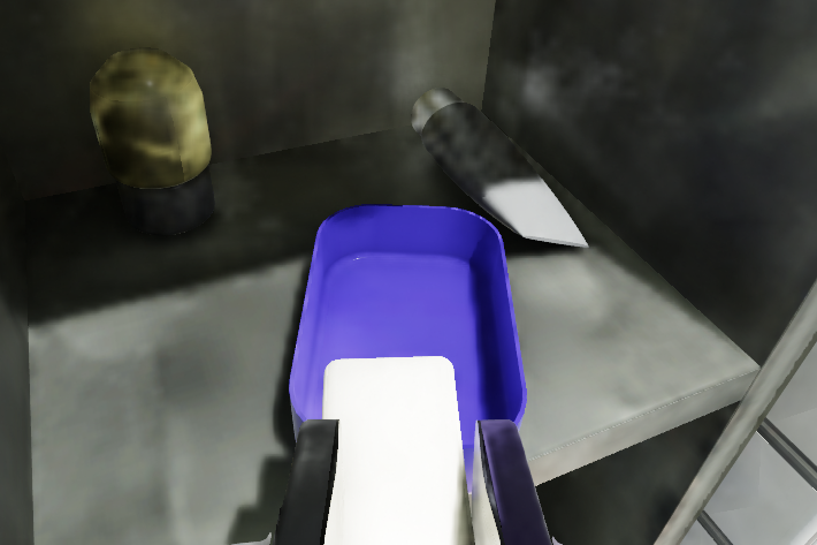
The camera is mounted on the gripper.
Laterally, the squeeze tube near (510, 175) lies away from the gripper tips by 4.8 centimetres to the right.
Laterally, the yellow rounded cylinder near (138, 121) lies away from the gripper tips by 9.4 centimetres to the left.
According to the wrist camera, the squeeze tube near (510, 175) sits relative to the claw's center line at 0.9 centimetres up.
The along-axis distance from the fingertips to the squeeze tube near (510, 175) works out to 17.6 centimetres.
The end-effector-frame vertical offset from the gripper line to the yellow rounded cylinder near (138, 121) comes out to 3.8 centimetres up.
